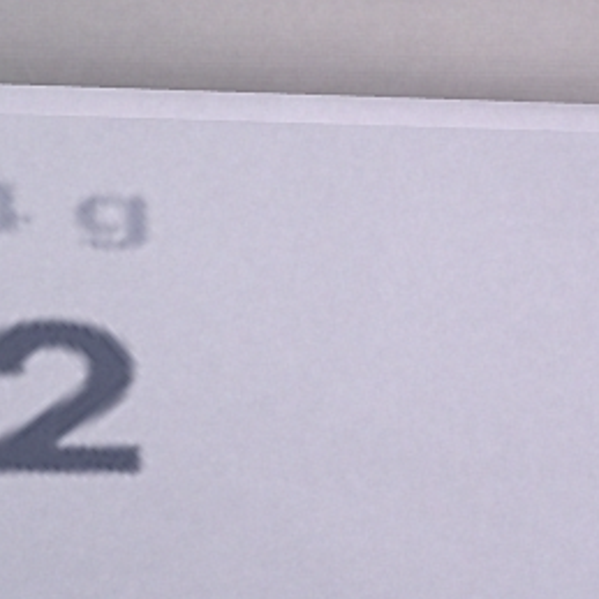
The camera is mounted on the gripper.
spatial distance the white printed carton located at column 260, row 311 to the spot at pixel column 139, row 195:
1.0 centimeters
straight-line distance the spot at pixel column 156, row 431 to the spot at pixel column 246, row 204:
1.4 centimeters
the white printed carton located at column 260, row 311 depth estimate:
8.7 centimeters
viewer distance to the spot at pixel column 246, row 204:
8.5 centimeters
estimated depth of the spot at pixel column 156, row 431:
8.8 centimeters
